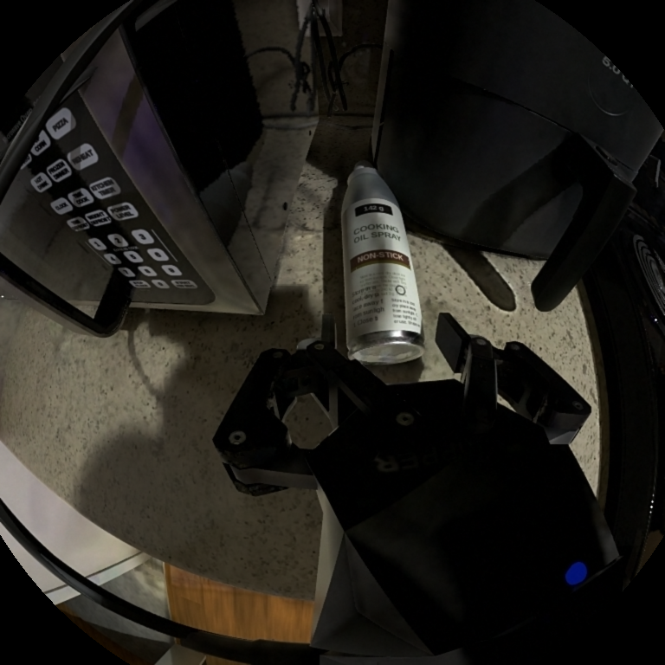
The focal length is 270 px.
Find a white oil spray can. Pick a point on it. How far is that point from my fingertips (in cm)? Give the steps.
Where the fingertips would meet: pixel (385, 323), depth ~ 17.1 cm
White oil spray can: pixel (396, 328), depth ~ 15.2 cm
Ahead = object depth - fingertip depth = 15.2 - 17.1 = -1.9 cm
Right of the fingertips ~ 0.3 cm
Down from the fingertips ~ 0.4 cm
Distance = sqrt(ahead**2 + right**2 + down**2) = sqrt((-1.9)**2 + 0.3**2 + 0.4**2) = 2.0 cm
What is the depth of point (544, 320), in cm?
20.8
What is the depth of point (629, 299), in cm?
15.2
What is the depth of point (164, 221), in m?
0.087
